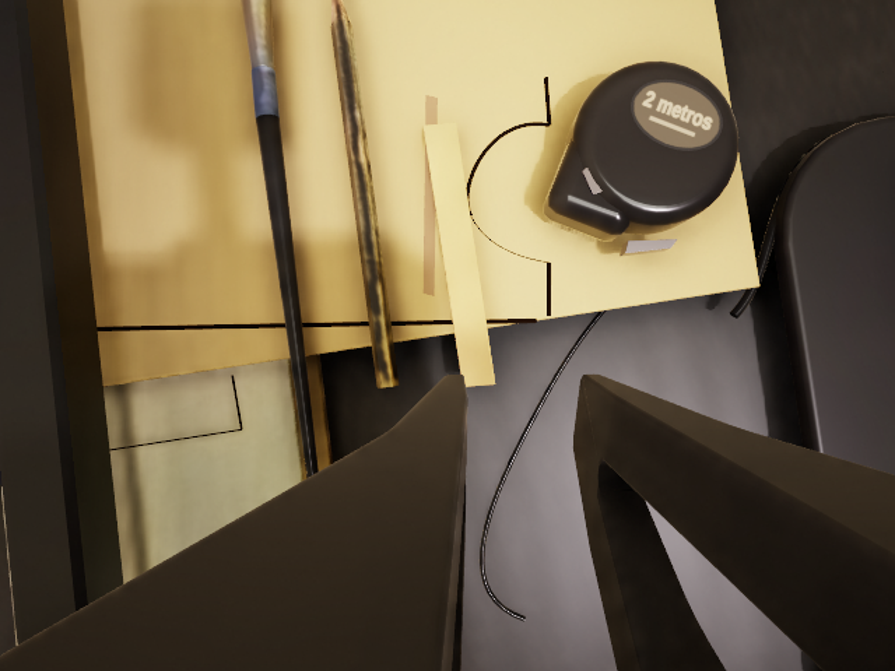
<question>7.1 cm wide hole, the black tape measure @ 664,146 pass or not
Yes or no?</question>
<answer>Yes.</answer>
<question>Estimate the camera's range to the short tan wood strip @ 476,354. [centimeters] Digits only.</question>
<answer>18.4</answer>
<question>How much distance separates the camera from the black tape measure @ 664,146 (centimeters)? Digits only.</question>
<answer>16.7</answer>
